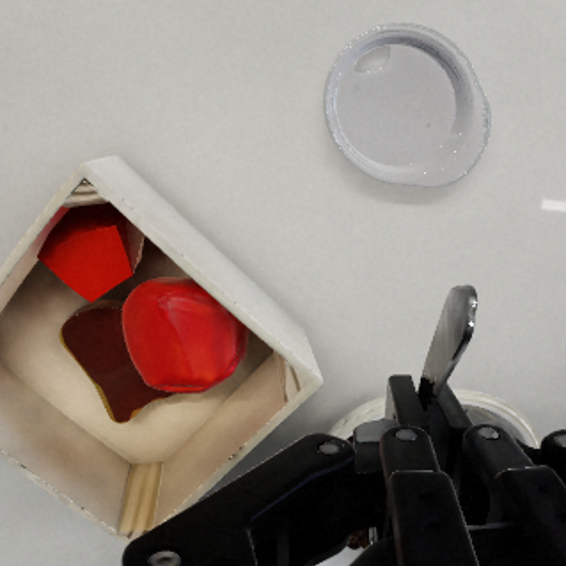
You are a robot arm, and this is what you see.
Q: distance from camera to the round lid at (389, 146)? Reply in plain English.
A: Estimated at 259 mm.
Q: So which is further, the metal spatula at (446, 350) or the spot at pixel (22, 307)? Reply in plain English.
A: It would be the spot at pixel (22, 307).
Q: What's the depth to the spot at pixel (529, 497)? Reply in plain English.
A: Maybe 84 mm.
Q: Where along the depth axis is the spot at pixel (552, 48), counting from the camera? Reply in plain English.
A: It's roughly 253 mm from the lens.
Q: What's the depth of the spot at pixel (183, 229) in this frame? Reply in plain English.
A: Roughly 238 mm.
